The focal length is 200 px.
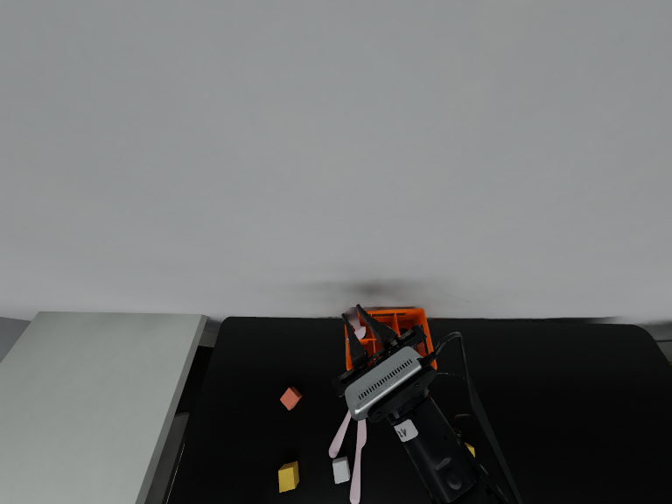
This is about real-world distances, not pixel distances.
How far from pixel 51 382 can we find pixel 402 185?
3.817 ft

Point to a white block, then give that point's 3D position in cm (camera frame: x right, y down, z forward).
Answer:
[339, 463], at (0.9, 47.8, 46.2)

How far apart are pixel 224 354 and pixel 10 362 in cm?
76.6

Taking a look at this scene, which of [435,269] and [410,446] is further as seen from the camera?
[435,269]

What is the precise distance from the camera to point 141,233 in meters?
0.249

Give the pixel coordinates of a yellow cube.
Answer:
(291, 472)

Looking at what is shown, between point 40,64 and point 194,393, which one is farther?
point 194,393

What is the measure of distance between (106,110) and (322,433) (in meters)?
0.674

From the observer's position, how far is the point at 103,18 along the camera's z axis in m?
0.093

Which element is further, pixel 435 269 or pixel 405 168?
pixel 435 269

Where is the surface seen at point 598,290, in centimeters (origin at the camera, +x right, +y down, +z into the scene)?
(47.6, 6.9, 37.0)

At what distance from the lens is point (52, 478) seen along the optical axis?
0.524m

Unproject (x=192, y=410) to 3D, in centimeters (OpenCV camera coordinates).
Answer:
(-84.8, 94.2, 121.1)

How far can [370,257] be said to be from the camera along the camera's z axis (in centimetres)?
29.2

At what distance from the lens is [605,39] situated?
0.311 ft

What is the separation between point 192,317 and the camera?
68.7cm

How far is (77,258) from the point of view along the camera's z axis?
12.73 inches

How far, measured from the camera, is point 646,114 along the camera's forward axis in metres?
0.121

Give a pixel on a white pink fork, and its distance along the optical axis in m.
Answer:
(339,437), 0.497 m

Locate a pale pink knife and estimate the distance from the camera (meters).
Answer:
(363,432), 0.500 meters

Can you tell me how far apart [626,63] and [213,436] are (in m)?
0.866
